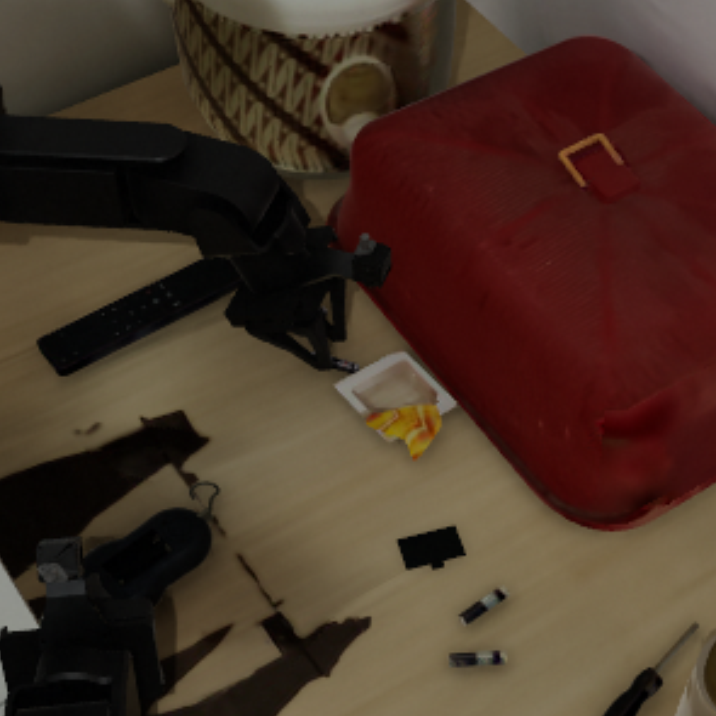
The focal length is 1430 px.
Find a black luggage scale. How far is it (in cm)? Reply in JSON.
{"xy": [183, 537], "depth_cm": 109.8}
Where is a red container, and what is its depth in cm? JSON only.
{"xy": [527, 241], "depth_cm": 115.1}
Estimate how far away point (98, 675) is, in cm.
91.8
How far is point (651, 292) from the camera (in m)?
1.123
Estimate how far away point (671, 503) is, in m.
1.170
